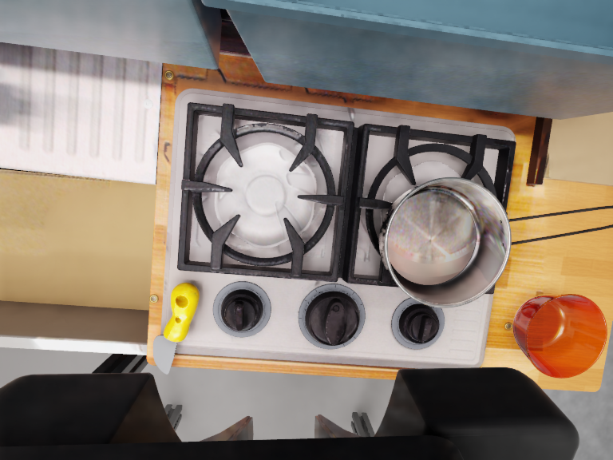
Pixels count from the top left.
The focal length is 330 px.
Along the camera's viewing axis, the spot at <2, 242> is 36.8 centimeters out.
Along the camera's viewing axis, the spot at <227, 176> is 27.5 centimeters out.
Along the camera's viewing axis, the translucent orange bowl located at <552, 319> is 32.1 centimeters out.
Along the camera's viewing axis, the stove knob located at <417, 319> is 29.4 centimeters out.
Along the camera's viewing axis, the knife located at <186, 312> is 27.2 centimeters out.
